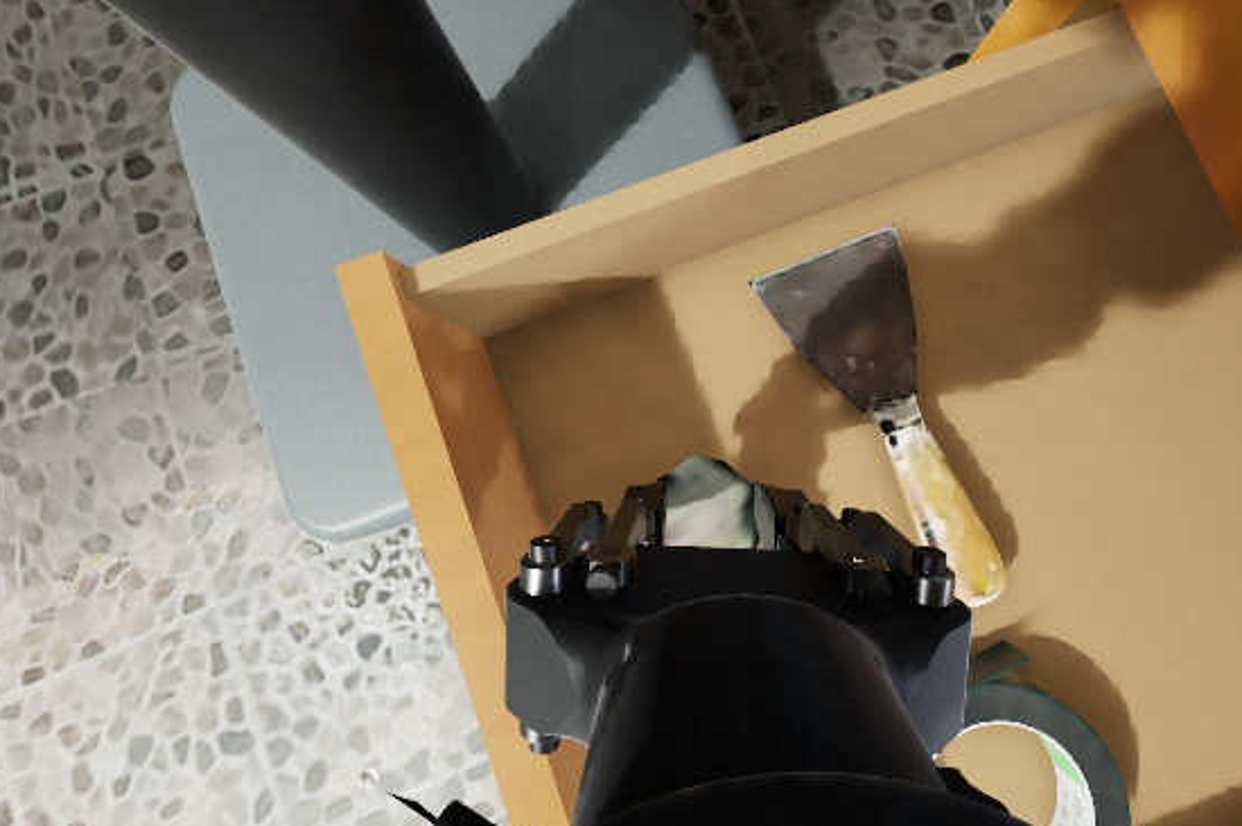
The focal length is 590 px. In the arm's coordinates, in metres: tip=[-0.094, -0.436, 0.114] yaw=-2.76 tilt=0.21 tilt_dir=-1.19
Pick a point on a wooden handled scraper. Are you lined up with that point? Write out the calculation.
Wooden handled scraper: at (859, 350)
Going straight down, the gripper lands at: (706, 482)
Offset right in the picture ≈ 0.069 m
Offset up in the picture ≈ 0.061 m
Picture right, in the arm's axes = (cos(yaw), sin(yaw)) = (cos(-2.76), sin(-2.76)) = (-0.928, -0.372)
Picture up, in the arm's axes = (-sin(yaw), cos(yaw)) = (0.372, -0.928)
Move = offset right × picture right + offset up × picture up = 0.069 × (-0.928, -0.372) + 0.061 × (0.372, -0.928) = (-0.041, -0.082) m
Target = tip + move = (-0.094, -0.436) + (-0.041, -0.082) = (-0.135, -0.518) m
Distance to move = √((-0.041)² + (-0.082)²) = 0.092 m
Lined up (within 0.02 m)? 0.092 ≥ 0.02, so no
